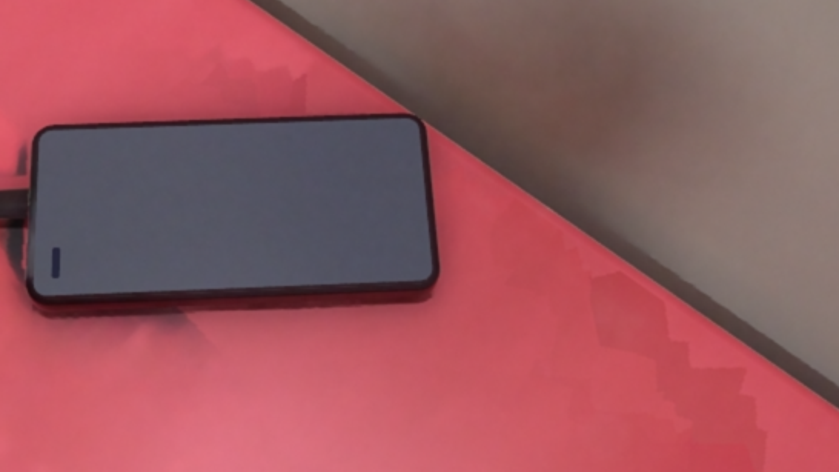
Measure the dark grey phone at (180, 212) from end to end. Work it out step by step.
Real size ~ 15.5 cm
Endpoints: (27, 219), (434, 202)
Size in pixels = sqrt((434 - 27)**2 + (219 - 202)**2) = 407 px
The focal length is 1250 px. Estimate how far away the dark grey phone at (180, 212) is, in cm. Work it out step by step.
Distance = focal length * real size / size in pixels = 1250 * 15.5 / 407 = 47.6 cm
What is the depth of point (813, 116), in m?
0.374
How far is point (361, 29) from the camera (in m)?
0.526
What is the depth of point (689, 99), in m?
0.410
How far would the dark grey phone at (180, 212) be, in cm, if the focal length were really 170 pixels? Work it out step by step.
Distance = focal length * real size / size in pixels = 170 * 15.5 / 407 = 6.5 cm
